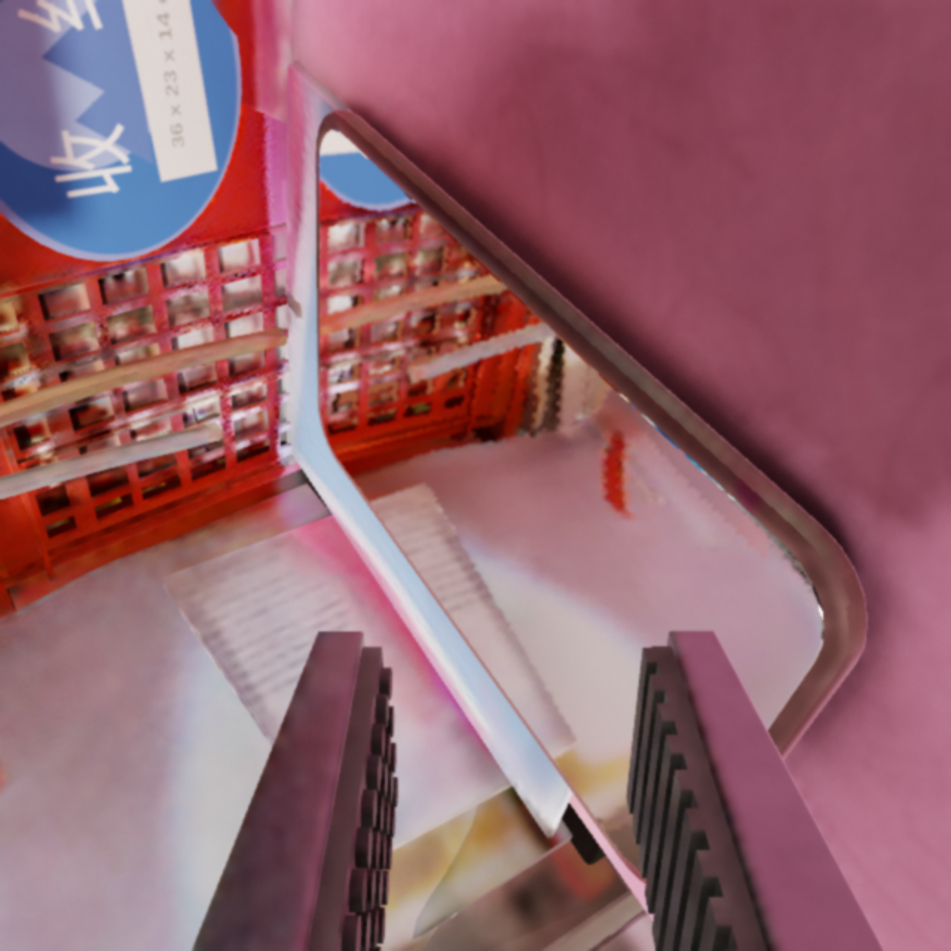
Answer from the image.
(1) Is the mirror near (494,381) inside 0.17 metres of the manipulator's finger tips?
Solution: yes
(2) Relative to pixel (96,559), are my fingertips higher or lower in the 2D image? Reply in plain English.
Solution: In the 2D image, the fingertips appear lower than pixel (96,559).
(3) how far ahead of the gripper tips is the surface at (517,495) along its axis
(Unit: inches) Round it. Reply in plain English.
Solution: The approach depth from the fingertips to the surface at (517,495) is about 4 inches.
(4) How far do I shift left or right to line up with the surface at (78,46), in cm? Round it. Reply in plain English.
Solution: Lining my fingers up with the surface at (78,46) takes a sideways move of 11 centimetres left.
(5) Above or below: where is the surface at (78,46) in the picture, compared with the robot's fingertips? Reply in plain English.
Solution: The surface at (78,46) appears above the robot's fingertips in the picture.
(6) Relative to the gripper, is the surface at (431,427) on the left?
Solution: yes
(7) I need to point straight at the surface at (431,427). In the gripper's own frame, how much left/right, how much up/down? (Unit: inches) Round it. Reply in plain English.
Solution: The alignment correction needed for the surface at (431,427) in the end effector's frame is 1 inch left and 1 inch down.
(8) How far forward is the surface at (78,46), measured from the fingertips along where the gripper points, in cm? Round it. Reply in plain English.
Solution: The fingertips would draw even with the surface at (78,46) after a forward move of 18 centimetres.
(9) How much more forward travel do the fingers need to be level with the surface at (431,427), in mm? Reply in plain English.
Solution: To be level with the surface at (431,427), the gripper must still advance 144 millimetres.
